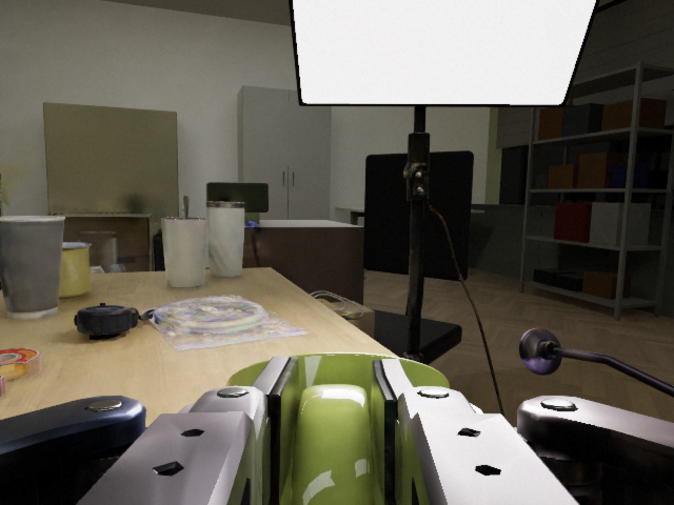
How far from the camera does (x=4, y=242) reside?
2.023ft

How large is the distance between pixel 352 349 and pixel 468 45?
0.390 meters

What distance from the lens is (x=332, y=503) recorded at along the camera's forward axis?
92 mm

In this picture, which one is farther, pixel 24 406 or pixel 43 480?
pixel 24 406

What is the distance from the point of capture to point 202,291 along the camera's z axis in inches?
33.33

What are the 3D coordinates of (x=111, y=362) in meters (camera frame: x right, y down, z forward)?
(-0.234, 0.114, 0.487)

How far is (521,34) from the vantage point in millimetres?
555

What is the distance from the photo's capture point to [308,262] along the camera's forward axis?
77.53 inches

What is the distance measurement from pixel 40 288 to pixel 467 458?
73.1cm

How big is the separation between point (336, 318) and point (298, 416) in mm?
578

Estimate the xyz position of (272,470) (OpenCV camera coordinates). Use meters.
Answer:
(-0.012, 0.040, 0.087)

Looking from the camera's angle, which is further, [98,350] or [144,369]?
[98,350]

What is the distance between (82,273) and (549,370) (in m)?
0.729

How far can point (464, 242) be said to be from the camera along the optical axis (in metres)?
1.646

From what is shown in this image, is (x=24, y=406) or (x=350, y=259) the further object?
(x=350, y=259)

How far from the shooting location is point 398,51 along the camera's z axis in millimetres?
580

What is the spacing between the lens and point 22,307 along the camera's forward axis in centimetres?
63.7
